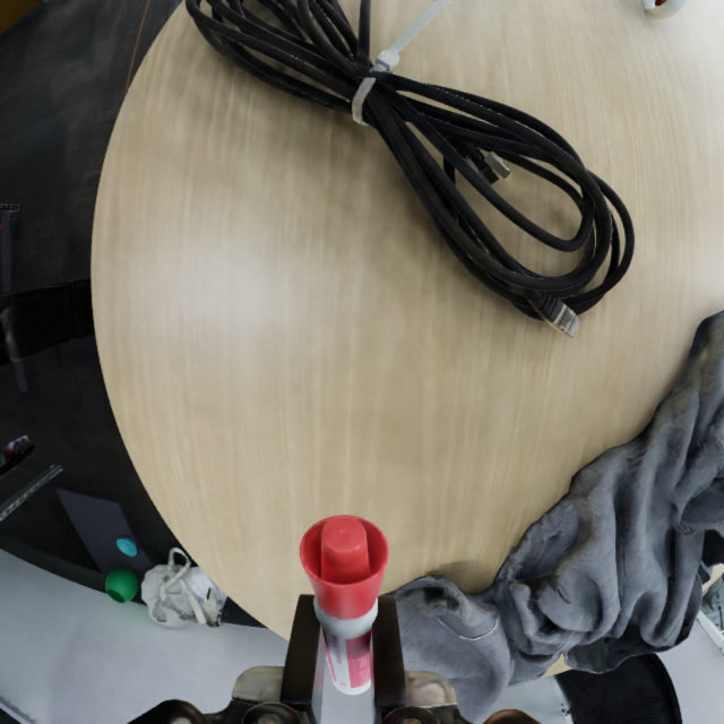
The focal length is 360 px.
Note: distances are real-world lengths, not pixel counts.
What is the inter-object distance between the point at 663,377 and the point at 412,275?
194 mm

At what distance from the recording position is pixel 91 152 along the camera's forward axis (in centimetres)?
75.3

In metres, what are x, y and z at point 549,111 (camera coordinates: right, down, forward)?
(0.104, -0.139, 0.146)

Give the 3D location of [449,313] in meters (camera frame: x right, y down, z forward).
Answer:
(0.044, -0.024, 0.176)

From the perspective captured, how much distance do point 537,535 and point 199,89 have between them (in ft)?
1.127

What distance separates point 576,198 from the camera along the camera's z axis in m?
0.149

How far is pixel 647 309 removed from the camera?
6.95 inches

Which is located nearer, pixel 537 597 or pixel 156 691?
pixel 537 597

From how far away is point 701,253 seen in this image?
0.545 feet

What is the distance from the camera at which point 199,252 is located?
16.5 cm

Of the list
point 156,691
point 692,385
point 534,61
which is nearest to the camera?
point 534,61

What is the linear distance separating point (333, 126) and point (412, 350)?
12.1cm

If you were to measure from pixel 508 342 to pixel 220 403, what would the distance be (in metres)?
0.159

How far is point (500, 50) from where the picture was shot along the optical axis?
136 millimetres

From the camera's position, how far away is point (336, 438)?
0.632 ft

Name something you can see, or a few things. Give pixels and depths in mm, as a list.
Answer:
- round green container (123,584): 1071 mm
- carrier bag (177,600): 1071 mm

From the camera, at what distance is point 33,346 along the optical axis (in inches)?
10.70

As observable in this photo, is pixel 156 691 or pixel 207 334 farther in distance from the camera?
pixel 156 691
